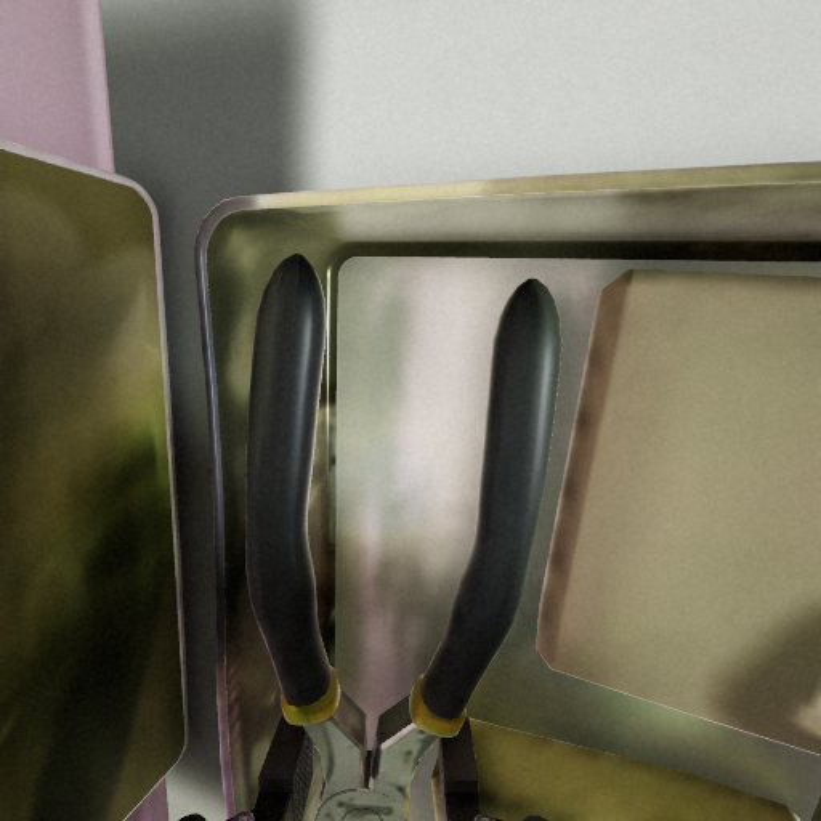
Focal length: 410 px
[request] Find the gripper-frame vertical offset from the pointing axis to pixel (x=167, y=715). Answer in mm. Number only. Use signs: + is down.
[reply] 40
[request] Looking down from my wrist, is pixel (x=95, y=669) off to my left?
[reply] Yes
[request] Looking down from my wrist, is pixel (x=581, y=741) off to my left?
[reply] No
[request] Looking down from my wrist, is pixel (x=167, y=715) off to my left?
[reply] Yes
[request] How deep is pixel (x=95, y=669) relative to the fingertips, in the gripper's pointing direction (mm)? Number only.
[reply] 29
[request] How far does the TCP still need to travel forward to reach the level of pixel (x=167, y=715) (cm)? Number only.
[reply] 5.7
